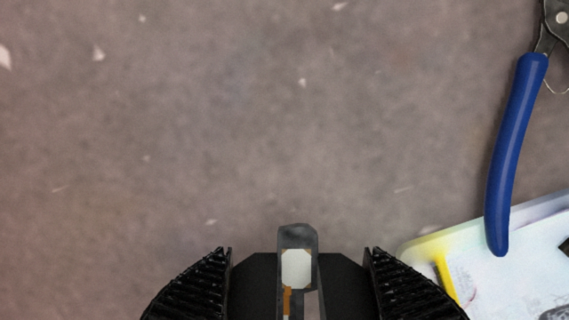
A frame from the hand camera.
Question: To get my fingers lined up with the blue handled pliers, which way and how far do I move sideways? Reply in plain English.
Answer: 4.2 in right to line up with the blue handled pliers.

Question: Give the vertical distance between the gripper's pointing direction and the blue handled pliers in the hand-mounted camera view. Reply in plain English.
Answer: Should be 3.2 in up.

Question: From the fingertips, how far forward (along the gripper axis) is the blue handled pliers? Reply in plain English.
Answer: 2.2 in in the pointing direction.

